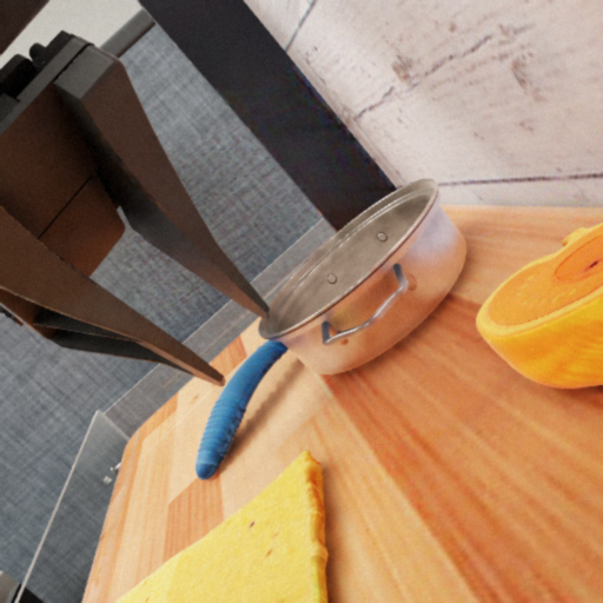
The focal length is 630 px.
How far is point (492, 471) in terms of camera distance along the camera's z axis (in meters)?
0.147

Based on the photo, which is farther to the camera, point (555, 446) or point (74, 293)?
point (74, 293)

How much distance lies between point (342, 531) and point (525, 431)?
0.057m

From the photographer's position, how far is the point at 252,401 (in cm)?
31.7

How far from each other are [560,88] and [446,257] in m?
0.079

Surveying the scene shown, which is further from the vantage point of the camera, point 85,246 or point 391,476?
point 85,246

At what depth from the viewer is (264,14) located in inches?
13.91

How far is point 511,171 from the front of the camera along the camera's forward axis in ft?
0.805

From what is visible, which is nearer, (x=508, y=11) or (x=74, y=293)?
(x=508, y=11)

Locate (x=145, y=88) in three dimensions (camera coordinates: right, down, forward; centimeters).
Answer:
(-11.2, -15.2, 45.0)

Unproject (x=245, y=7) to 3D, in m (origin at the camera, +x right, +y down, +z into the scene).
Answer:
(-0.033, -0.172, 0.366)

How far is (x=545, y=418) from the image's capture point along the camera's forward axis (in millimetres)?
148

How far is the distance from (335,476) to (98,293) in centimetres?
10.4

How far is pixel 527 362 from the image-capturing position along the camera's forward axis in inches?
5.28

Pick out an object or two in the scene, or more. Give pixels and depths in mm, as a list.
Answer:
- spoon (226,418): 278 mm
- silver metal container (402,265): 232 mm

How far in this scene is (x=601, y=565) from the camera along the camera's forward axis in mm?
108

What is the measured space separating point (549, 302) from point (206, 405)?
271mm

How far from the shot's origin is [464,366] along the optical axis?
0.193 meters
